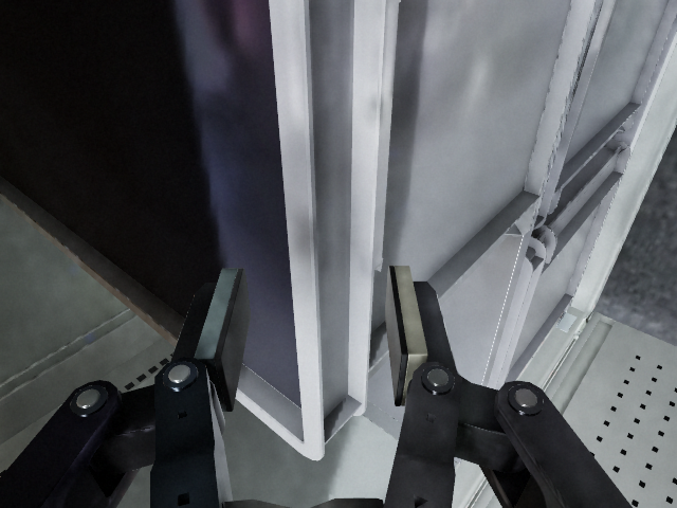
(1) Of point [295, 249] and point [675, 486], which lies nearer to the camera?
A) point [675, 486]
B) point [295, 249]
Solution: B)
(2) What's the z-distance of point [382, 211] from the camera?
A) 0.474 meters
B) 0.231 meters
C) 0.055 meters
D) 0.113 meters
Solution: B)
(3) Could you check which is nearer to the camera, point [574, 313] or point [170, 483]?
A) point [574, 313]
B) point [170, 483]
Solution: B)
